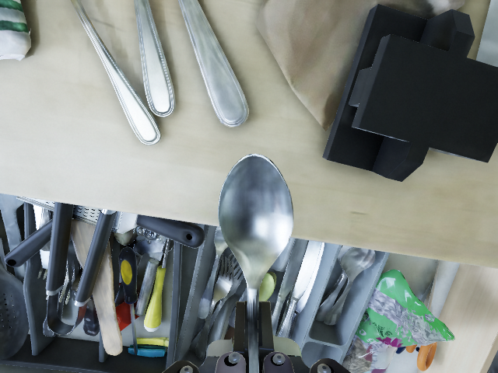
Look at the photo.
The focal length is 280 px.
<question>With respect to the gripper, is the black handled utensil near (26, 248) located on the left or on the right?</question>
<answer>left</answer>
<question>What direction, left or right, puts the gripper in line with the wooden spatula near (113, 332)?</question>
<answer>left</answer>
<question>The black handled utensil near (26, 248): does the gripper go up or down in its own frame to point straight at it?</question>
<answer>down</answer>
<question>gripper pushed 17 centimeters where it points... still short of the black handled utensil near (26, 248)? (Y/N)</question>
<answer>Y</answer>
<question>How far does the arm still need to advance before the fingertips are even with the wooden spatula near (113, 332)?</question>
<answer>20.4 centimeters</answer>
